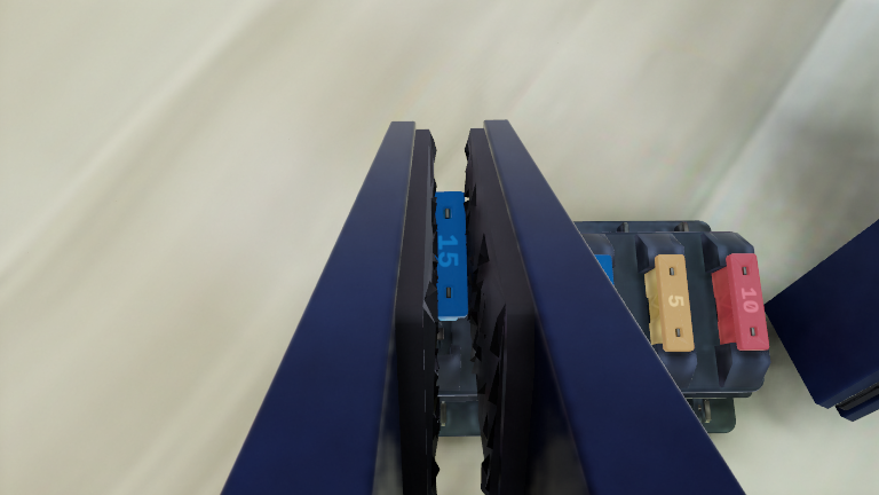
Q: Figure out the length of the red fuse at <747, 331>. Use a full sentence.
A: Tip to tip, the red fuse at <747, 331> measures about 1.9 cm.
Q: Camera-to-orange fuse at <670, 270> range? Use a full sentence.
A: The orange fuse at <670, 270> is at a depth of 11.9 cm.
